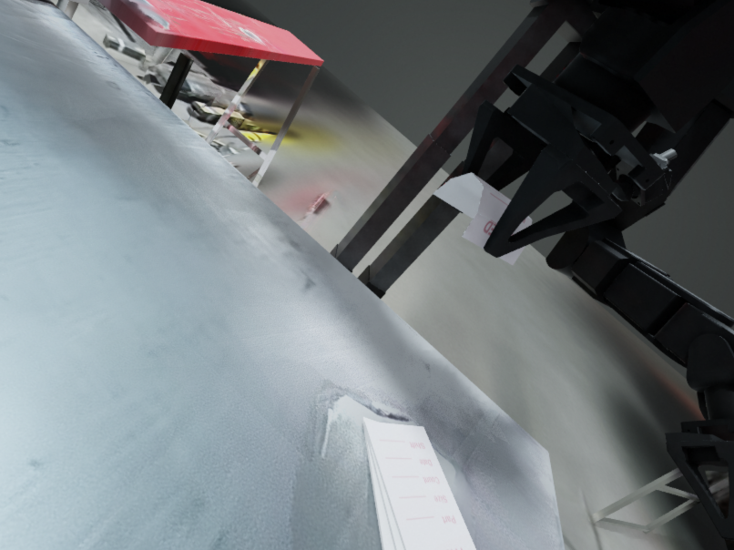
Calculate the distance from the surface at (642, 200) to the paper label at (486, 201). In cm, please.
Around 13.2 centimeters.

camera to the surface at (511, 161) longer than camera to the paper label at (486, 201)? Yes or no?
yes

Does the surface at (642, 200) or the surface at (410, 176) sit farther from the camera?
The surface at (410, 176).

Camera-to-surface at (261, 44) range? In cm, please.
That's 103.6 centimeters.

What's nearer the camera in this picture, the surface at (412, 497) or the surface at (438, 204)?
The surface at (412, 497).

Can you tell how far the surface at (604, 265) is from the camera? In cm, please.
It's 65.0 centimeters away.

